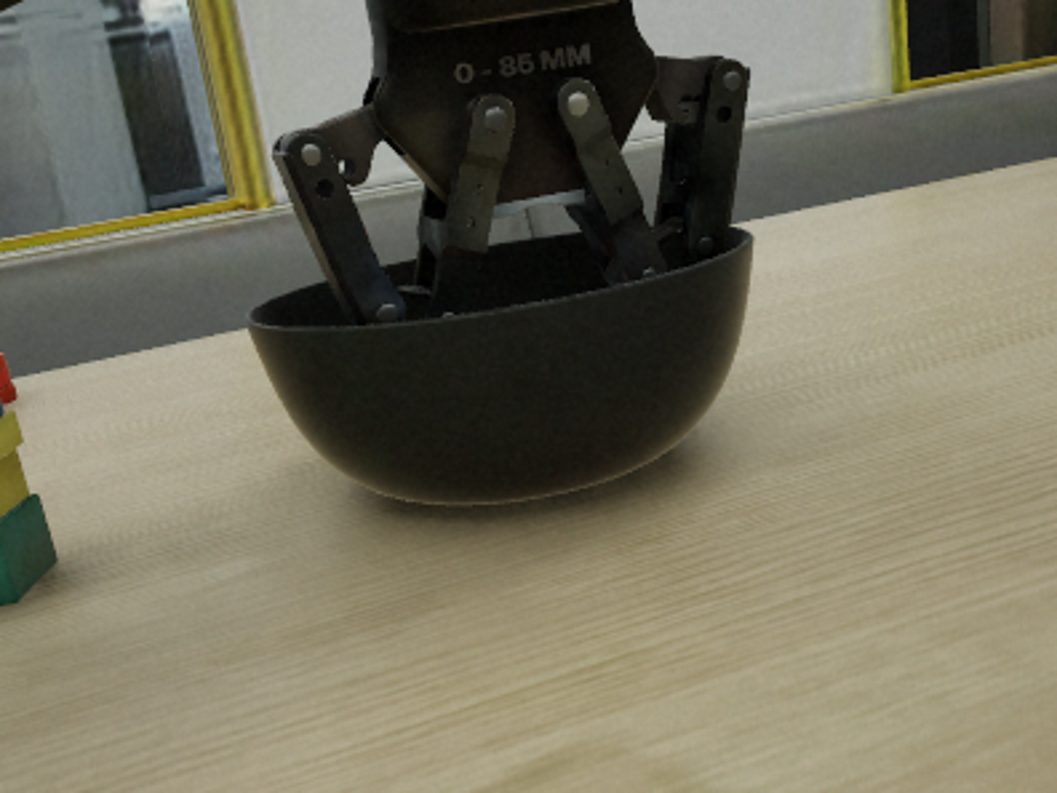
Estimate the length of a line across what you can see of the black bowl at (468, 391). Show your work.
Physical size ≈ 14.1 cm
Edge pixels: (289, 416), (744, 325)
Size in pixels = √((744 - 289)² + (416 - 325)²) = 464 px
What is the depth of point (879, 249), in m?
0.700
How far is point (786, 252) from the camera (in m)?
0.753
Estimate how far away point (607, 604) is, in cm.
26.4
